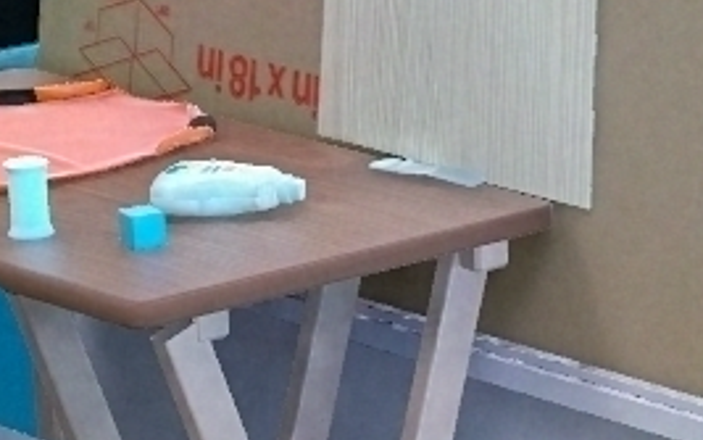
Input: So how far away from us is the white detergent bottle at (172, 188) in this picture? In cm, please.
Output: 313
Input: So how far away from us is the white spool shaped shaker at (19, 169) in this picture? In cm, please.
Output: 310
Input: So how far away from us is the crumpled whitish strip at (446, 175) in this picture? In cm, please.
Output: 320
